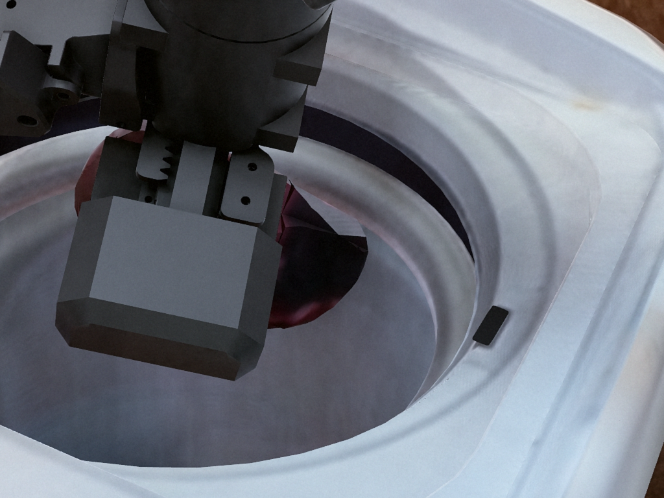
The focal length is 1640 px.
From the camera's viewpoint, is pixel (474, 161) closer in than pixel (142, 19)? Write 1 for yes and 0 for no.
0
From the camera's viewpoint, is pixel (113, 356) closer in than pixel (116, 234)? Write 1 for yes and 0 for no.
0
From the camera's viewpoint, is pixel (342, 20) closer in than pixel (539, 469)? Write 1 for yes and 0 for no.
0
